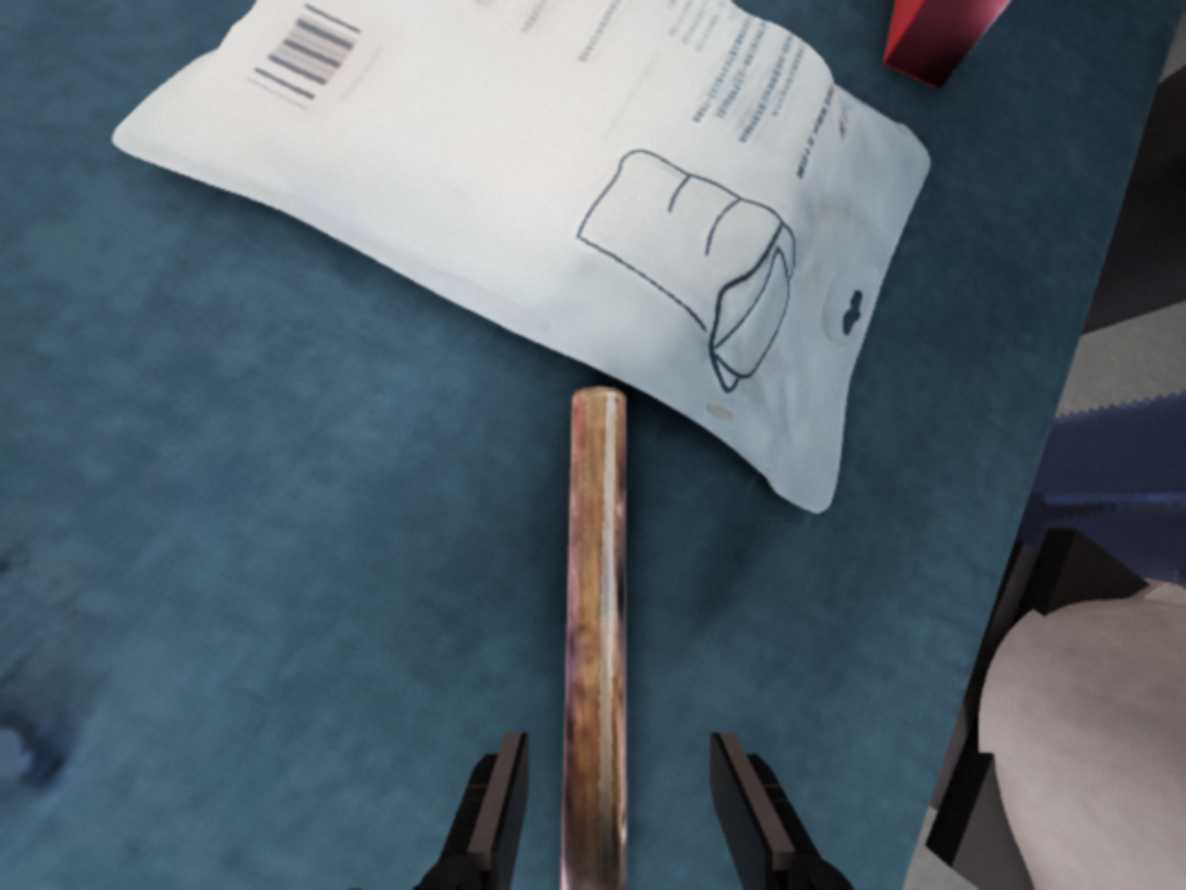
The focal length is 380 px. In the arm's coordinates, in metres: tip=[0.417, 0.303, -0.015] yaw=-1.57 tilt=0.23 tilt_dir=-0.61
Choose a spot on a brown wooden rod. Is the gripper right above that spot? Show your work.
Brown wooden rod: at (588, 670)
Going straight down, the gripper lands at: (608, 729)
Error right in the picture ≈ -0.008 m
Error up in the picture ≈ 0.019 m
Picture right, in the arm's axes = (cos(yaw), sin(yaw)) = (cos(-1.57), sin(-1.57)) = (0.001, -1.000)
Picture up, in the arm's axes = (-sin(yaw), cos(yaw)) = (1.000, 0.001)
Move = error right × picture right + error up × picture up = -0.008 × (0.001, -1.000) + 0.019 × (1.000, 0.001) = (0.019, 0.008) m
Goal = tip + move = (0.417, 0.303) + (0.019, 0.008) = (0.436, 0.311) m
Length of the move = √(0.019² + 0.008²) = 0.021 m
Lined up (within 0.02 m)? 0.021 ≥ 0.02, so no
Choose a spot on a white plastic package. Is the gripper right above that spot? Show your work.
White plastic package: at (677, 173)
Going straight down, the gripper lands at: (608, 729)
Error right in the picture ≈ 0.026 m
Error up in the picture ≈ 0.216 m
Picture right, in the arm's axes = (cos(yaw), sin(yaw)) = (cos(-1.57), sin(-1.57)) = (0.001, -1.000)
Picture up, in the arm's axes = (-sin(yaw), cos(yaw)) = (1.000, 0.001)
Move = error right × picture right + error up × picture up = 0.026 × (0.001, -1.000) + 0.216 × (1.000, 0.001) = (0.216, -0.026) m
Goal = tip + move = (0.417, 0.303) + (0.216, -0.026) = (0.633, 0.277) m
Length of the move = √(0.216² + (-0.026)²) = 0.218 m
Lined up (within 0.02 m)? 0.218 ≥ 0.02, so no
